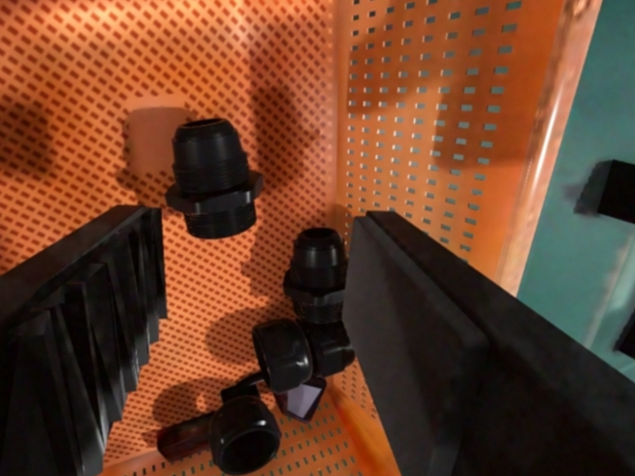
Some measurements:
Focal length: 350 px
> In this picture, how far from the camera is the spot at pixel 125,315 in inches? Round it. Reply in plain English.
Seen from the camera, the spot at pixel 125,315 lies at a depth of 2 inches.
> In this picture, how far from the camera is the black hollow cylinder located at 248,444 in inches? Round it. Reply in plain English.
Seen from the camera, the black hollow cylinder located at 248,444 lies at a depth of 8 inches.
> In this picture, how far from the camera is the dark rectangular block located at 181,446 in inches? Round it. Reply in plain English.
Seen from the camera, the dark rectangular block located at 181,446 lies at a depth of 8 inches.
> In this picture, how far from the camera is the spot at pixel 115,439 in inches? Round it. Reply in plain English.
Seen from the camera, the spot at pixel 115,439 lies at a depth of 8 inches.
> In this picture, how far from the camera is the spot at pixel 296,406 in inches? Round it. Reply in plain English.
Seen from the camera, the spot at pixel 296,406 lies at a depth of 9 inches.
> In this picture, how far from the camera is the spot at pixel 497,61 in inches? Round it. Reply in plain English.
Seen from the camera, the spot at pixel 497,61 lies at a depth of 5 inches.
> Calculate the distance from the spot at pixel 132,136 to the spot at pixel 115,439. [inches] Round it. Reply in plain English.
The 3D distance between the spot at pixel 132,136 and the spot at pixel 115,439 comes to 7 inches.
